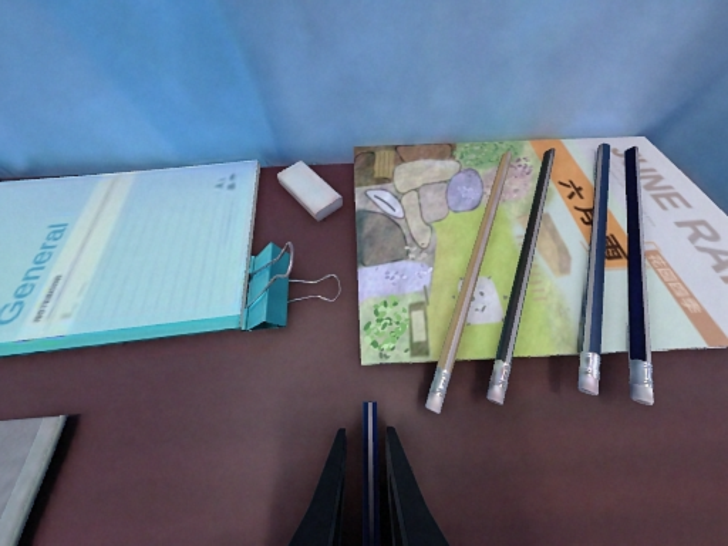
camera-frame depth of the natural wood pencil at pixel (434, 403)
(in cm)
about 10.0 centimetres

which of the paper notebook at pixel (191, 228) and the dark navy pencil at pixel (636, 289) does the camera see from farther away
the paper notebook

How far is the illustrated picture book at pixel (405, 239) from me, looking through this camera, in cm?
about 14.2 centimetres

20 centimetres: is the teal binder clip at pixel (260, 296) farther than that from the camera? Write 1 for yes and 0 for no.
0

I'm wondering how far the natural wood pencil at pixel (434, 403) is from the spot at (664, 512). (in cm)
about 11.4 centimetres

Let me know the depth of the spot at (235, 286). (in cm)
about 14.2 centimetres

